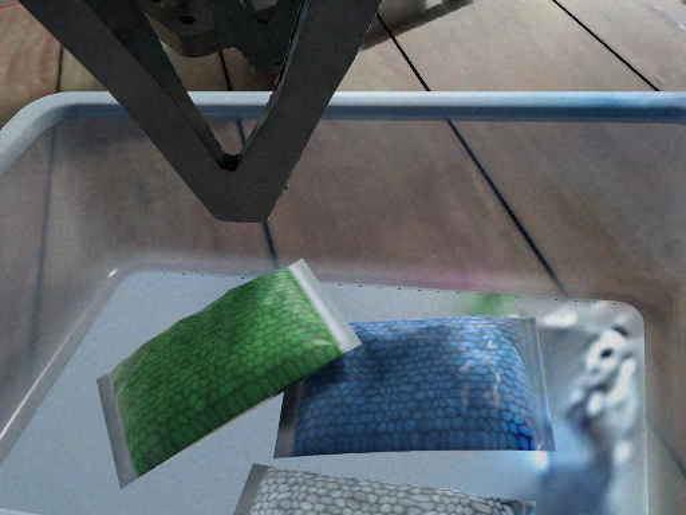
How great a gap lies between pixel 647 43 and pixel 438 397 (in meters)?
0.225

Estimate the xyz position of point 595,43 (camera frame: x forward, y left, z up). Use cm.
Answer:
(36.1, -11.2, 9.5)

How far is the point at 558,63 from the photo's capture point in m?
0.353

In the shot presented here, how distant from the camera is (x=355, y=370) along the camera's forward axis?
0.215m

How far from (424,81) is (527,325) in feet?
0.528

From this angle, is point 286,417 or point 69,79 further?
point 69,79

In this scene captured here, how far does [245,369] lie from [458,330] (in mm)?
58

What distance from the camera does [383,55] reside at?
1.251 feet

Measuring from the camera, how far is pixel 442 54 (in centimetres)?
37.4

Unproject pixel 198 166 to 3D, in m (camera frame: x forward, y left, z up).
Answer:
(0.160, 0.028, 0.018)

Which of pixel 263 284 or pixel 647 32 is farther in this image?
pixel 647 32

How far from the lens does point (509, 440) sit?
19.9cm

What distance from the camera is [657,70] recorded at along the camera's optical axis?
33.7 centimetres

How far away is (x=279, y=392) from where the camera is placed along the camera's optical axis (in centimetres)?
20.9

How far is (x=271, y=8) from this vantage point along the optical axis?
0.350 metres

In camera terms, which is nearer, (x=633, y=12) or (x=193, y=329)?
(x=193, y=329)
